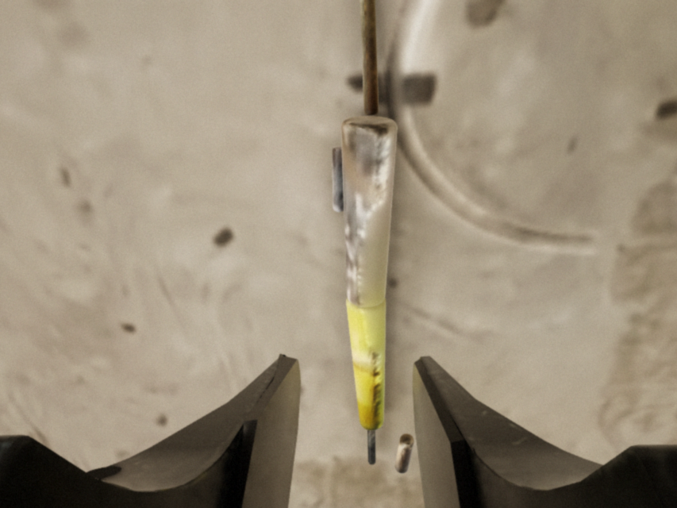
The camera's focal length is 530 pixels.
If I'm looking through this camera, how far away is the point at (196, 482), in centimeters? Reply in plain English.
Looks like 6.9 centimetres.
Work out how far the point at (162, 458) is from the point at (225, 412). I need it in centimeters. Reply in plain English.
Best guess: 2.1 centimetres.
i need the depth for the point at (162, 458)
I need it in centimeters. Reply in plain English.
Maybe 8.0 centimetres.
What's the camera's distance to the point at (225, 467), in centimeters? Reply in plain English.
Maybe 8.2 centimetres.
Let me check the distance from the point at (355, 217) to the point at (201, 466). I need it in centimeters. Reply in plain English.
Estimated: 10.1 centimetres.
